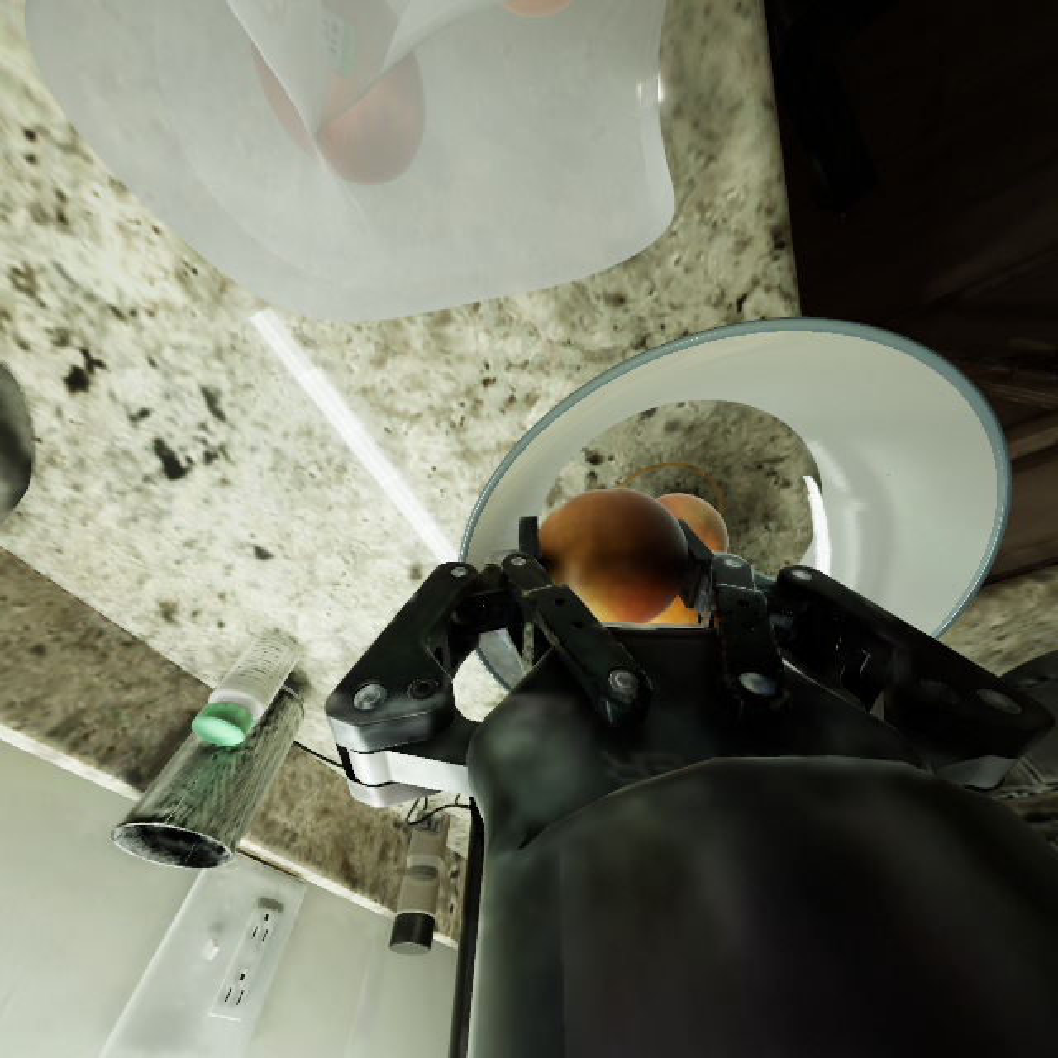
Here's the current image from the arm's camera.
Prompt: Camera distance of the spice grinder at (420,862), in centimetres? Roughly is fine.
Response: 53 centimetres

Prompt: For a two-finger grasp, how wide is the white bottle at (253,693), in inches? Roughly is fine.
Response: 2 inches

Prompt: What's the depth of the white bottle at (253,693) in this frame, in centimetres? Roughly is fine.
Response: 34 centimetres

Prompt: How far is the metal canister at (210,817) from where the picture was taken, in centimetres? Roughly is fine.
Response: 30 centimetres

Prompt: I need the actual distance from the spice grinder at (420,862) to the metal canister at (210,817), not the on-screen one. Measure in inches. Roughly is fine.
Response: 13 inches

